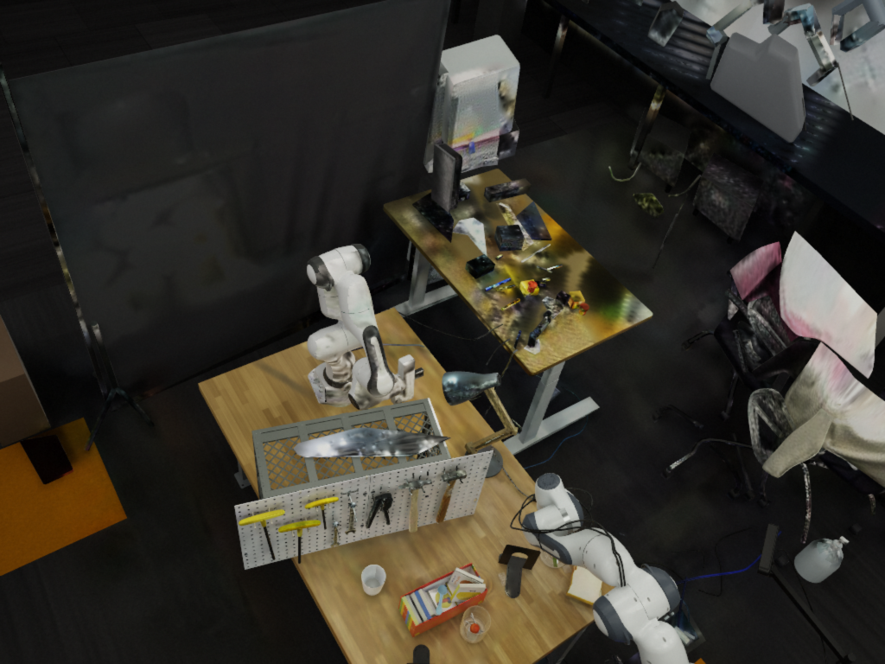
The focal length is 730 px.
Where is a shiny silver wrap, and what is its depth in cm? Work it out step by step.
Location: (337, 448)
Edge pixels: (298, 443), (445, 440)
Span in pixels = sqrt((445 - 298)**2 + (443 - 440)**2) = 147 px
Physical span ~ 46.3 cm
Depth = focal length * physical span / span in pixels = 730 * 46.3 / 147 = 229.9 cm
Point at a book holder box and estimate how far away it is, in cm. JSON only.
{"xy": [436, 584], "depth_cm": 238.9}
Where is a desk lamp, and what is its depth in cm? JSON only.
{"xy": [455, 384], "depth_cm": 243.6}
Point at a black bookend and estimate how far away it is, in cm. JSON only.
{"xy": [510, 588], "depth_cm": 246.9}
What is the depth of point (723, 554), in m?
3.46
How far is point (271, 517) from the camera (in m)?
2.13
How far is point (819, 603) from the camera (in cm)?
335.2
